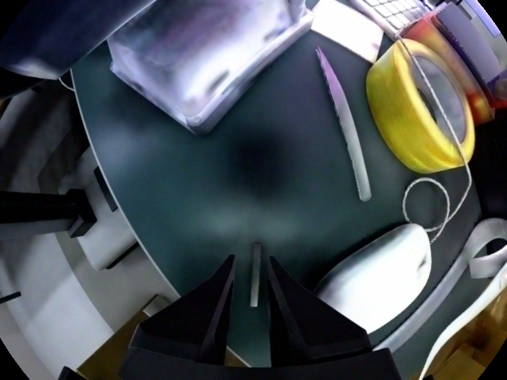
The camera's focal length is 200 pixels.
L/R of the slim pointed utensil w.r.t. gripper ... Right.
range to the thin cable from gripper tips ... 16.4 cm.
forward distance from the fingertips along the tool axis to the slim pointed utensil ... 5.0 cm.
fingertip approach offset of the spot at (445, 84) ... 4.3 cm.
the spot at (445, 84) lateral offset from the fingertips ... 17.4 cm right.
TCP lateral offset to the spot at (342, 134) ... 6.5 cm right.
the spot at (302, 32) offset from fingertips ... 4.0 cm right; 15.5 cm up; 7.4 cm forward.
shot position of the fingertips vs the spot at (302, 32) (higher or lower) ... Lower.
